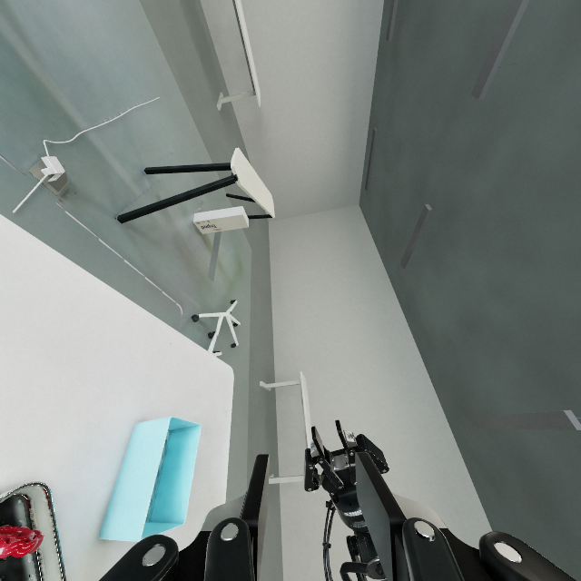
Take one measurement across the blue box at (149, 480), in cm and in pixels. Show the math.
Actual span ≈ 12.6 cm
Edges: (119, 471), (189, 494)
Span in pixels = sqrt((189 - 119)^2 + (494 - 471)^2) = 74 px
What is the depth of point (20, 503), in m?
0.22
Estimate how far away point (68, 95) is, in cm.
112.2
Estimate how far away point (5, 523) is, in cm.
20.8
